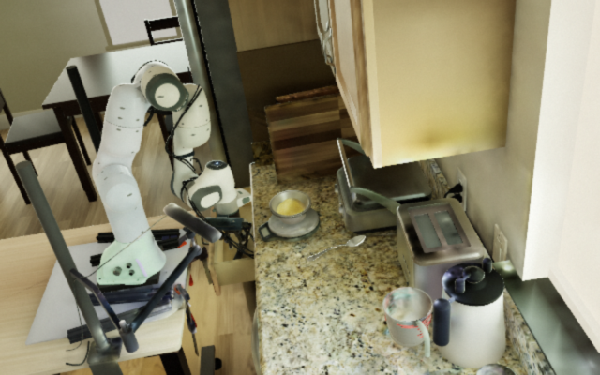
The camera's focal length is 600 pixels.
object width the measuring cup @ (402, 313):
0.11 m
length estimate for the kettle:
0.25 m
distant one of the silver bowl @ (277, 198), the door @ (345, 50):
The silver bowl
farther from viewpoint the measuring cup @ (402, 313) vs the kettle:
The measuring cup
